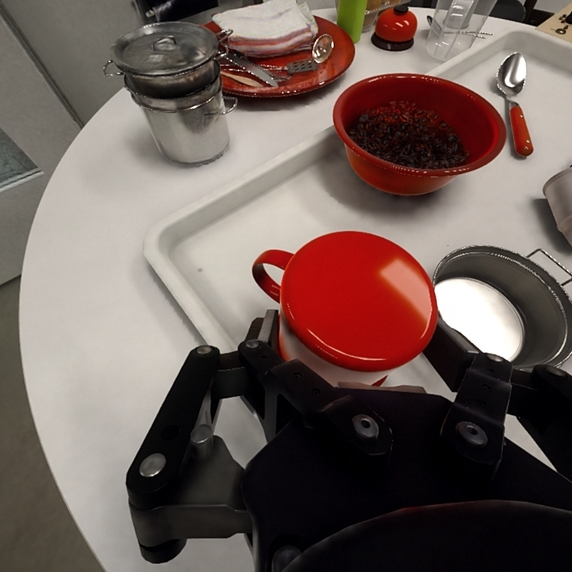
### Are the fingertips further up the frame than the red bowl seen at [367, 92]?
No.

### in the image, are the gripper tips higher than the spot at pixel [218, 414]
Yes.

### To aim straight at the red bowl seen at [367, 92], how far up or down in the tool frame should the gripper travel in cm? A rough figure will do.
Estimate: 17 cm up.

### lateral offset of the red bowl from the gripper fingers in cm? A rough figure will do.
From here, 4 cm right.

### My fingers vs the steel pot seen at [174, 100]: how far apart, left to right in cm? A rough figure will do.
15 cm left.

